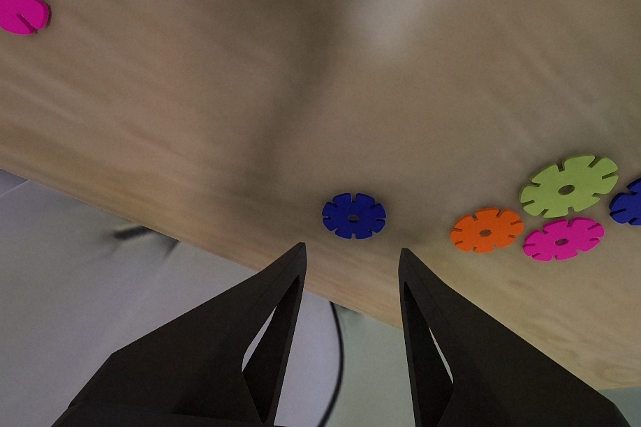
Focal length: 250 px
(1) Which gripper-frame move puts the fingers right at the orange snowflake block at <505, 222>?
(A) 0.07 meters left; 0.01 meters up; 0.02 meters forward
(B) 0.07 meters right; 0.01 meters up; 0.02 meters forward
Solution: (B) 0.07 meters right; 0.01 meters up; 0.02 meters forward
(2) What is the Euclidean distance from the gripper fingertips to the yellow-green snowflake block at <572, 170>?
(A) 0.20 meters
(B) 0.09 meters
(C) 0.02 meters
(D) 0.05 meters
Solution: (B) 0.09 meters
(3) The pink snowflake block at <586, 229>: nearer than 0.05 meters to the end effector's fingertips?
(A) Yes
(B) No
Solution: (B) No
